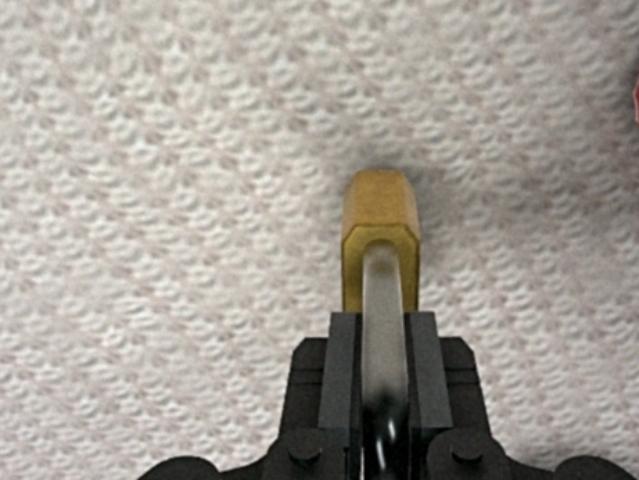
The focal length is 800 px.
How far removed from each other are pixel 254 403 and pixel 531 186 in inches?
4.21

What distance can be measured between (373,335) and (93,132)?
10.2 centimetres

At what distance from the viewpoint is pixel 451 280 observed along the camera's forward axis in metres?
0.224

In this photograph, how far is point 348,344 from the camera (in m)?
0.150

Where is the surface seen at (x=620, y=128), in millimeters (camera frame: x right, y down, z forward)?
(77, -29, 199)

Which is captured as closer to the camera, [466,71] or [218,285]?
[466,71]

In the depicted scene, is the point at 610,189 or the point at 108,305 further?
the point at 108,305

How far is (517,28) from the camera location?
0.189 metres

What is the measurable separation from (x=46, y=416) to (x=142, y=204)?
8.2 centimetres

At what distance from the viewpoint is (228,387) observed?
0.807 ft

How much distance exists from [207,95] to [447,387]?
0.100 meters

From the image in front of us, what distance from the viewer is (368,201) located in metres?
0.189

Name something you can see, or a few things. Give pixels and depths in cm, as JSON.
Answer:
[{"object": "gold padlock", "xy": [374, 262], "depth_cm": 17.1}]

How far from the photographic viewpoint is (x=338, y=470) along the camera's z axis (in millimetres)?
121

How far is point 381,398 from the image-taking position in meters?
0.135

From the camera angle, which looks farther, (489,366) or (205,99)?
(489,366)

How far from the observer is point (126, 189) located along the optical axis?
21.6 cm

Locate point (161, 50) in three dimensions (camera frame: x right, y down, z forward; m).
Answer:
(-0.039, -0.047, 0.198)
